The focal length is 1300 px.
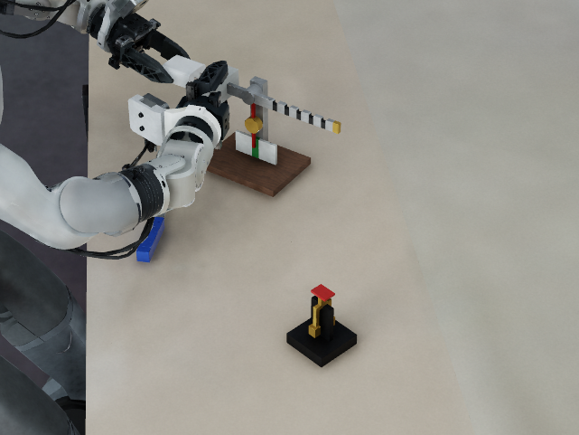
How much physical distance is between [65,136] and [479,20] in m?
1.420

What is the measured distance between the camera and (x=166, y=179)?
1.461m

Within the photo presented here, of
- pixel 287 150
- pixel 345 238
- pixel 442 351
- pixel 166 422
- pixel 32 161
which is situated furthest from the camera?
pixel 32 161

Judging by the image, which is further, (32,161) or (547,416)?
(32,161)

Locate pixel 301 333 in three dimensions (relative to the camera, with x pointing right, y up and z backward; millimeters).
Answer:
(13, -129, -1451)

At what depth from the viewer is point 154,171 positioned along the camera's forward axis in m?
1.451

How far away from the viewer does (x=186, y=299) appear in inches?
59.75

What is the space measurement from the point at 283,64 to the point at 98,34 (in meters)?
0.334

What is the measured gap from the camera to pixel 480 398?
1389 millimetres

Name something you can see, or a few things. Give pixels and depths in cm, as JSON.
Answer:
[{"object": "red-topped toy", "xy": [320, 293], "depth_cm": 141.0}, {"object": "brown-based apparatus", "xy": [256, 171], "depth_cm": 170.1}]

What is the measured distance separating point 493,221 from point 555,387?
0.297m

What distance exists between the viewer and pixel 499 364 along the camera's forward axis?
4.683 ft

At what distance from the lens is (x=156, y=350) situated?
1450mm

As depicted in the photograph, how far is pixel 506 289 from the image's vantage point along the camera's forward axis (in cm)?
153.4

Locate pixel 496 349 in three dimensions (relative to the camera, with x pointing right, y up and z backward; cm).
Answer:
(23.0, -14.7, -144.7)

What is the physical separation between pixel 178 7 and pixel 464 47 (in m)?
0.462

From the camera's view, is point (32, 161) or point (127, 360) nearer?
point (127, 360)

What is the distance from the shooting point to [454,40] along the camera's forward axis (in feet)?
6.561
